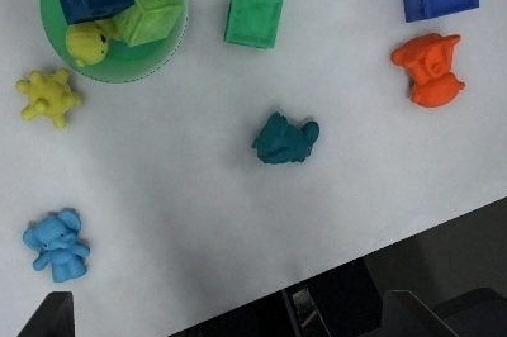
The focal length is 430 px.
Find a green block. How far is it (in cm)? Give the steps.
Location: (261, 13)
Edges: (228, 15), (278, 23)
Size in pixels = √((278 - 228)² + (23 - 15)²) = 51 px
True size ≈ 5.5 cm
Distance from the camera = focal length × true size / size in pixels = 430 × 5.5 / 51 = 46.4 cm
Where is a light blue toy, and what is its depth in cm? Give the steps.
Location: (60, 235)
Edges: (46, 217), (70, 278)
Size in pixels = √((70 - 46)² + (278 - 217)²) = 66 px
True size ≈ 8.7 cm
Distance from the camera = focal length × true size / size in pixels = 430 × 8.7 / 66 = 56.7 cm
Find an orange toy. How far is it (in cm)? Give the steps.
Location: (426, 93)
Edges: (424, 35), (430, 107)
Size in pixels = √((430 - 424)² + (107 - 35)²) = 72 px
True size ≈ 8.2 cm
Distance from the camera = focal length × true size / size in pixels = 430 × 8.2 / 72 = 49.0 cm
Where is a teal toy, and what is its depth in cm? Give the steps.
Location: (280, 146)
Edges: (259, 134), (311, 148)
Size in pixels = √((311 - 259)² + (148 - 134)²) = 54 px
True size ≈ 6.6 cm
Distance from the camera = focal length × true size / size in pixels = 430 × 6.6 / 54 = 52.6 cm
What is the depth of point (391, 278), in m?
1.384
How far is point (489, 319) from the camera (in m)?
0.480
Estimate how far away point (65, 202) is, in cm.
57.2
